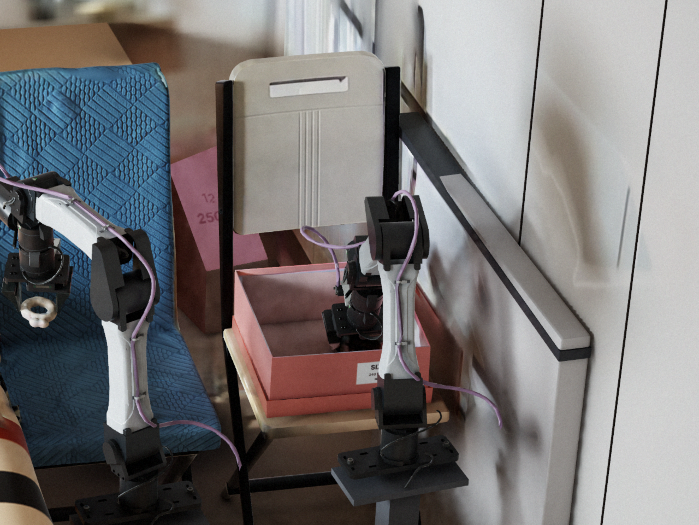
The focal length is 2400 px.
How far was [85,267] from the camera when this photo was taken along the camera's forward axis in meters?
4.400

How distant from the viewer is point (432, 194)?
4.340m

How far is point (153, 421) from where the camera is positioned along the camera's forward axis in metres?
3.831

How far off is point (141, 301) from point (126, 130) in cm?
65.9

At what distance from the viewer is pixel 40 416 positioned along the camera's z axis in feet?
13.759

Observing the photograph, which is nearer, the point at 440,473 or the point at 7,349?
the point at 440,473

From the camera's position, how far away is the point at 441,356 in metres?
4.385

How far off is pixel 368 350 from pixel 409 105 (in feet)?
1.959

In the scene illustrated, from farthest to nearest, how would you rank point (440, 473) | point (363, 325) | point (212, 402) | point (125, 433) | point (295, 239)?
point (295, 239), point (212, 402), point (363, 325), point (440, 473), point (125, 433)

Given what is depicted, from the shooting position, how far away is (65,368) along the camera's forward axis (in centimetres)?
433.9

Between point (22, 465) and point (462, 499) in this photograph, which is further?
point (462, 499)

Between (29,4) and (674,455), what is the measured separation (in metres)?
2.123

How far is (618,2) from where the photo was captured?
3619mm

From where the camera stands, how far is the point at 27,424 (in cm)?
416.9

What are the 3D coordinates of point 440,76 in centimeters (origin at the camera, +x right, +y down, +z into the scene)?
(16.8, -34.1, 440.8)

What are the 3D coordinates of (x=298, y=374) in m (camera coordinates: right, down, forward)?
(-0.089, 0.196, 4.203)

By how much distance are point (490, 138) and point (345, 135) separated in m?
0.349
